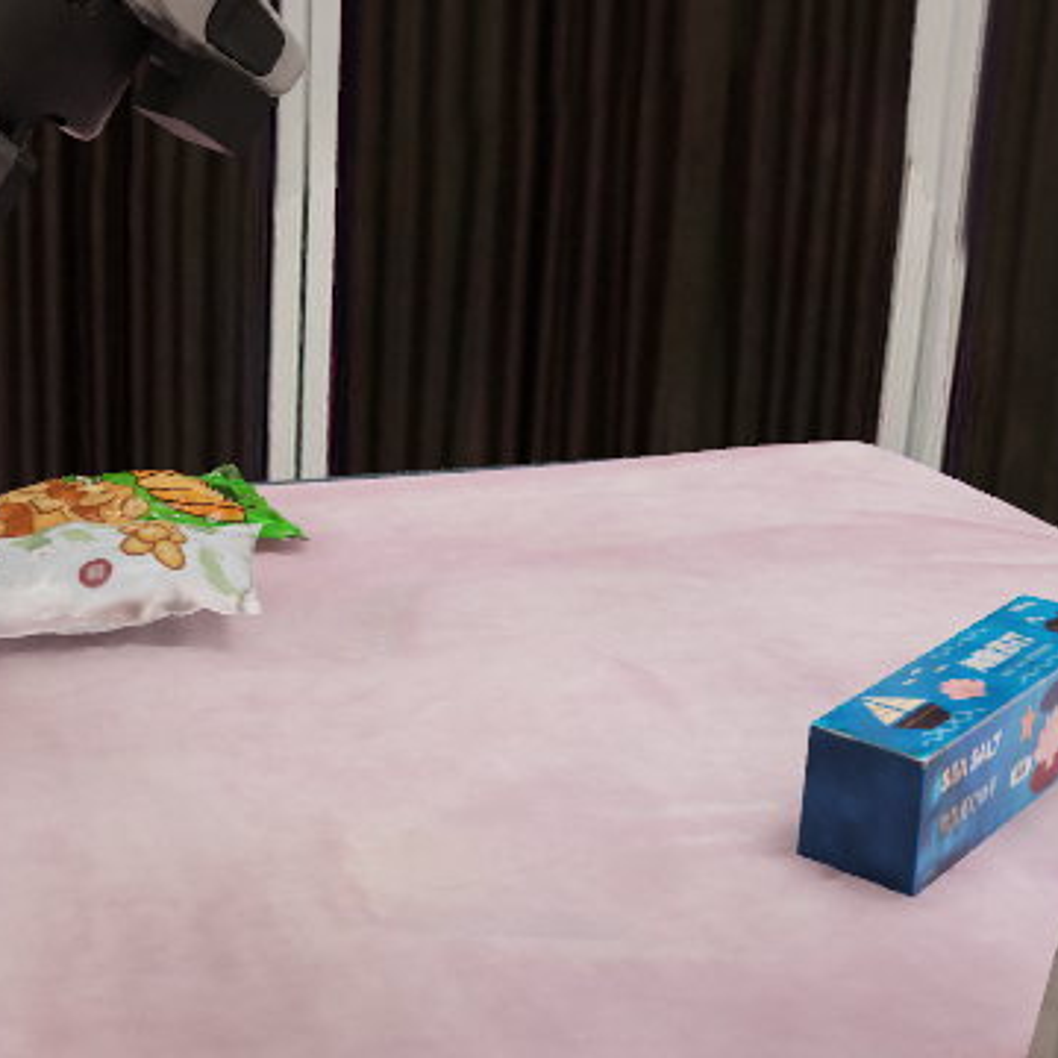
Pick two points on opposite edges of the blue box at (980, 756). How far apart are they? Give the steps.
Physical size ≈ 7.2 cm
Endpoints: (907, 664), (1022, 809)
Apparent size = √((1022 − 907)² + (809 − 664)²) = 185 px
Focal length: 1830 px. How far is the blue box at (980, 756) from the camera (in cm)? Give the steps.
Distance from the camera = focal length × physical size / apparent size = 1830 × 7.2 / 185 = 71.2 cm
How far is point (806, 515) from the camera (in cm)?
113.1
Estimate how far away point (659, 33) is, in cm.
138.1
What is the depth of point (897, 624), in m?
0.94
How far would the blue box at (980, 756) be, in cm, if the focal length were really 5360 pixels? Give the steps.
Distance from the camera = focal length × physical size / apparent size = 5360 × 7.2 / 185 = 208.6 cm
